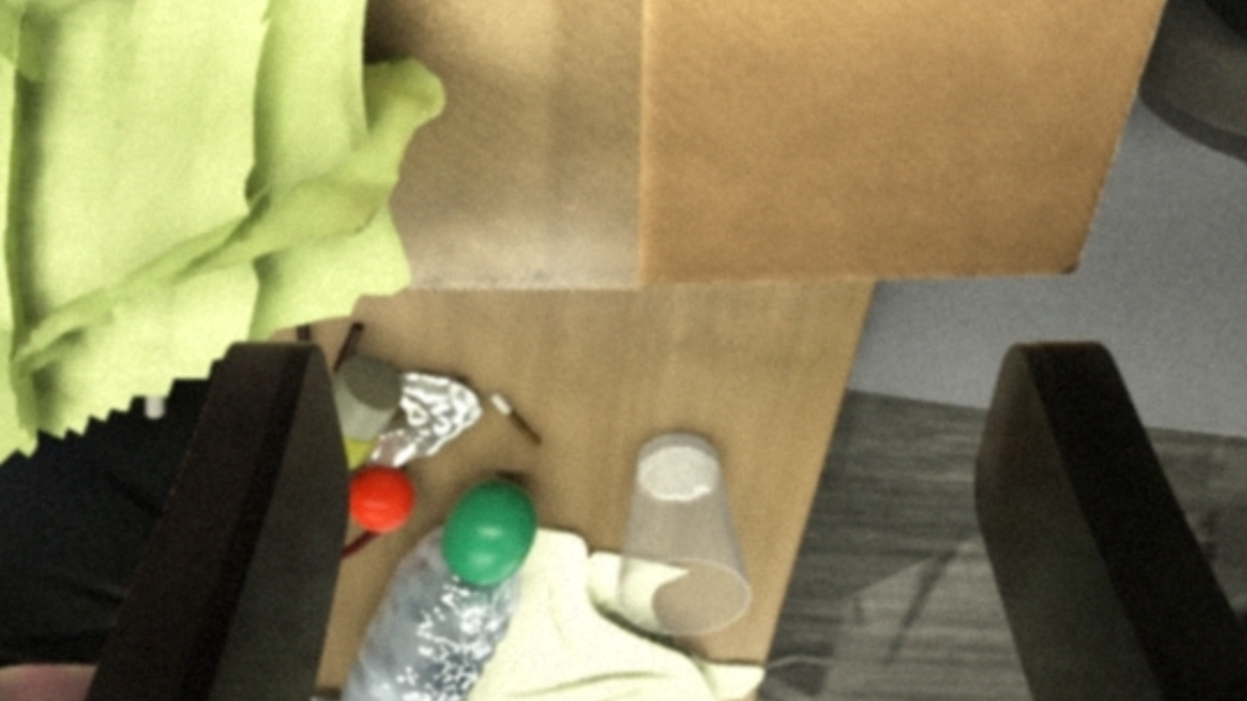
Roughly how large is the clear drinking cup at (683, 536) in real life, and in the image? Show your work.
True size ≈ 12.6 cm
Edge pixels: (683, 434), (683, 633)
Apparent size = 633 - 434 = 199 px
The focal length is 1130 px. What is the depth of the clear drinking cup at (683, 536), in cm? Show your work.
Distance from the camera = focal length · true size / apparent size = 1130 · 12.6 / 199 = 71.5 cm
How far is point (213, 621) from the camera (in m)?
0.074
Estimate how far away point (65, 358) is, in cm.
22.1
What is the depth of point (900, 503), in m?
1.976
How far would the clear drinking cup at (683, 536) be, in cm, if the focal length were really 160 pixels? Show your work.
Distance from the camera = focal length · true size / apparent size = 160 · 12.6 / 199 = 10.1 cm
